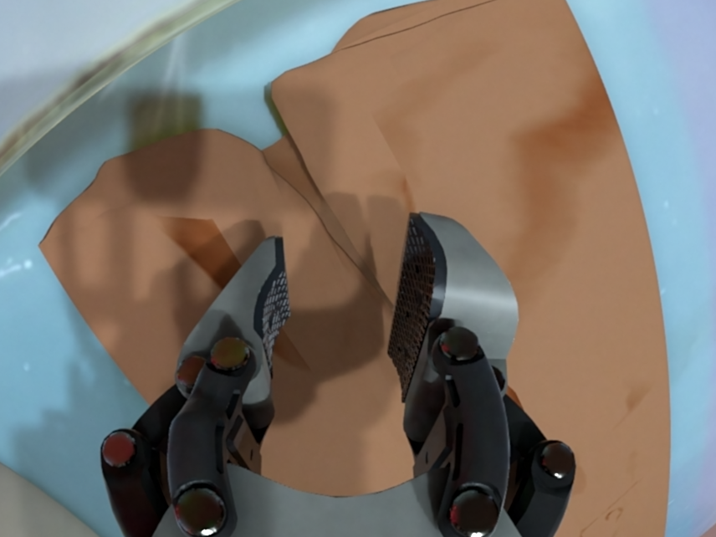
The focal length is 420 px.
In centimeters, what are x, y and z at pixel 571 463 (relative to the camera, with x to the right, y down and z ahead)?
(4.4, 4.1, 7.3)

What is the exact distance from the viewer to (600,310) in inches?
6.76

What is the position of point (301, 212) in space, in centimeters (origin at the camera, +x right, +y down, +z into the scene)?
(-2.0, -2.0, 14.6)

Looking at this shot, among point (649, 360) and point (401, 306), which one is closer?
point (401, 306)

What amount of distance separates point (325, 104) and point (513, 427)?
0.116 m

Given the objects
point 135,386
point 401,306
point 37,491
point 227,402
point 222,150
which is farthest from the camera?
point 37,491

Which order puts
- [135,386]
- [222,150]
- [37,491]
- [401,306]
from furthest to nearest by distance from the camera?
[37,491] → [135,386] → [222,150] → [401,306]

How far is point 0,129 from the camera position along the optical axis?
0.084 meters

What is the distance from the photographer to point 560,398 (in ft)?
0.612

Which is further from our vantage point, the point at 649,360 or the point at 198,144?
the point at 649,360

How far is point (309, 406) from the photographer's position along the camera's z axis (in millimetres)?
176

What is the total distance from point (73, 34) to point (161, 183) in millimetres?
70

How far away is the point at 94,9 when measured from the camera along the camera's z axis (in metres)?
0.077

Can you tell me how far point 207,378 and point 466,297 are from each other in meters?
0.054

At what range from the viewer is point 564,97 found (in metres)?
0.140

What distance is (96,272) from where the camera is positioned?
0.150 m

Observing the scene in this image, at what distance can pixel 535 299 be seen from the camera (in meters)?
0.167

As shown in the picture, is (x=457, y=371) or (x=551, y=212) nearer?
(x=457, y=371)

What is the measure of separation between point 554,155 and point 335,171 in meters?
0.086

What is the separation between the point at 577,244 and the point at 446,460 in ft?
0.413

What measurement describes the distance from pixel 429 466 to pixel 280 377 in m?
0.101

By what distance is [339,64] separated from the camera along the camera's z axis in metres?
0.132

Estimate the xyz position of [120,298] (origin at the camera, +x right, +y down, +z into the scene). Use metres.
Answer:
(-0.100, 0.014, 0.155)
